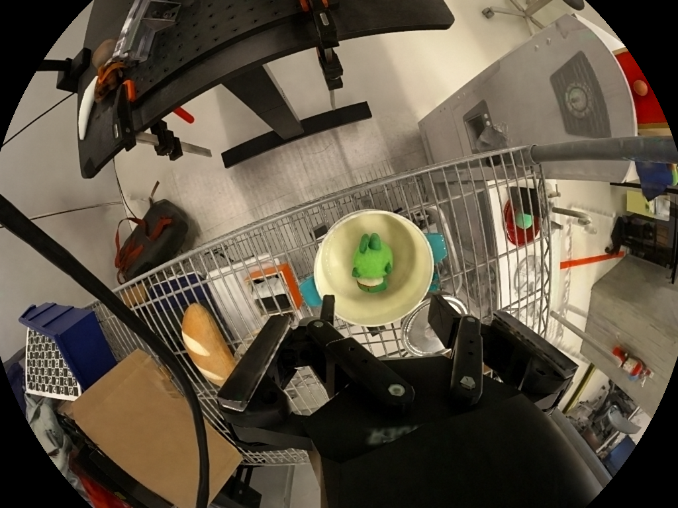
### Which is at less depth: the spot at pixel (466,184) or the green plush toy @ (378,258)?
green plush toy @ (378,258)

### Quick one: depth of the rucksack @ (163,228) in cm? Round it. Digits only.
81

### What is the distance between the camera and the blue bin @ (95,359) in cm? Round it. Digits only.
28

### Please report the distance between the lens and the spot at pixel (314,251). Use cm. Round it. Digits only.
105

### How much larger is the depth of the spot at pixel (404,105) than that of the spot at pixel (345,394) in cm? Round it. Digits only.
81

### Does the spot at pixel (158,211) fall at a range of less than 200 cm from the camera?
Yes.

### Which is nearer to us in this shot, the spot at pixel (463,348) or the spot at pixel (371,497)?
spot at pixel (371,497)

